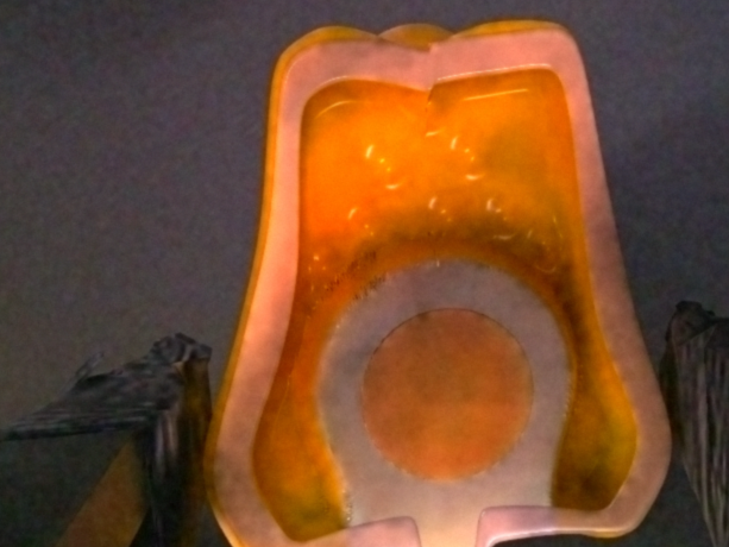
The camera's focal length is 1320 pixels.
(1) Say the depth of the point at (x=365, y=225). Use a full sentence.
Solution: Looking through the camera, the point at (x=365, y=225) is about 13.4 cm away.
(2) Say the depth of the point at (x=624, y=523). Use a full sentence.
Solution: Looking through the camera, the point at (x=624, y=523) is about 14.0 cm away.
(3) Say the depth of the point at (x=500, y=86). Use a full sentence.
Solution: Looking through the camera, the point at (x=500, y=86) is about 13.4 cm away.
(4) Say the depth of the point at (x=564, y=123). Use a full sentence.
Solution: Looking through the camera, the point at (x=564, y=123) is about 13.4 cm away.
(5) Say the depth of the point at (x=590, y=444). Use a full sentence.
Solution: Looking through the camera, the point at (x=590, y=444) is about 14.2 cm away.
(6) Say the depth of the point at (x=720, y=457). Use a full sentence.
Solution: Looking through the camera, the point at (x=720, y=457) is about 12.8 cm away.
